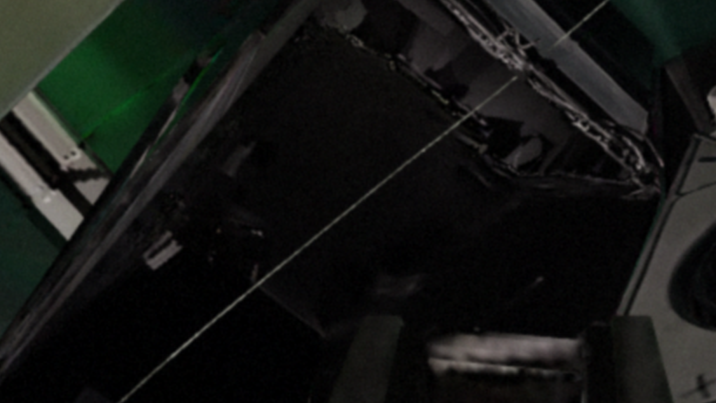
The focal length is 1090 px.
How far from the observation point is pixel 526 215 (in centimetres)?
37.3

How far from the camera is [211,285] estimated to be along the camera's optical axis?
1.483 feet

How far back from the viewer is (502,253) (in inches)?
14.53

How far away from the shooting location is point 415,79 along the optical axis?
39.5 centimetres

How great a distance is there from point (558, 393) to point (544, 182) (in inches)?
10.48

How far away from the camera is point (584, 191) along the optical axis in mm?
347

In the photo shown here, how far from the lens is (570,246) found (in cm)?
33.0

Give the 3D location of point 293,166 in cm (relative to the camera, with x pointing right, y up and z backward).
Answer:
(-2.4, 1.3, -43.0)

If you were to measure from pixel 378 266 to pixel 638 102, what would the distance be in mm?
148

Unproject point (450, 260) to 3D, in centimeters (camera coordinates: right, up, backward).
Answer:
(3.4, -2.2, -40.5)

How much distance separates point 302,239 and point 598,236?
0.159 metres

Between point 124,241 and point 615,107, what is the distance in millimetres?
207

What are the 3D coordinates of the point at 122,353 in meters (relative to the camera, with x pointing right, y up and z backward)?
(-0.082, -0.055, -0.410)

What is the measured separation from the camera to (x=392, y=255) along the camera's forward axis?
0.440 m

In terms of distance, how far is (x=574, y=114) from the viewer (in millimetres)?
301

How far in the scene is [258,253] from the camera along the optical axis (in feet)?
1.501
